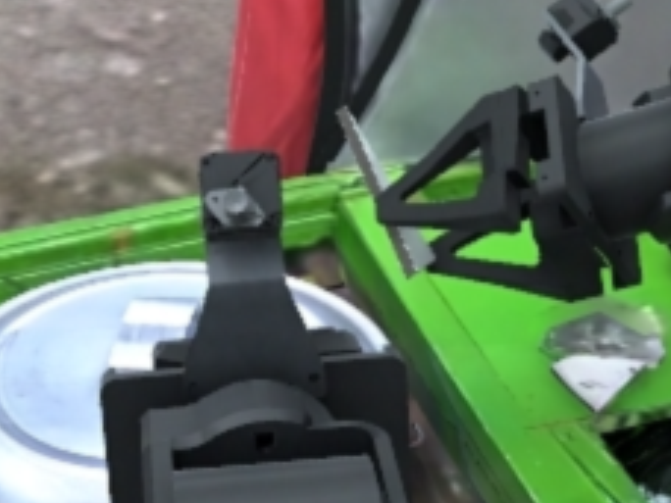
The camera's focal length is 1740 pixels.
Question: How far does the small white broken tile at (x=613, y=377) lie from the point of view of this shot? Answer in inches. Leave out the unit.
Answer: 37.9

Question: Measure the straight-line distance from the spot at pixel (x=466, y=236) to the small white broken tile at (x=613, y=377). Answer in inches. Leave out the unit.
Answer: 5.5

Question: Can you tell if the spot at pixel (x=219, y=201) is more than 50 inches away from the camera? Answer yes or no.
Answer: no

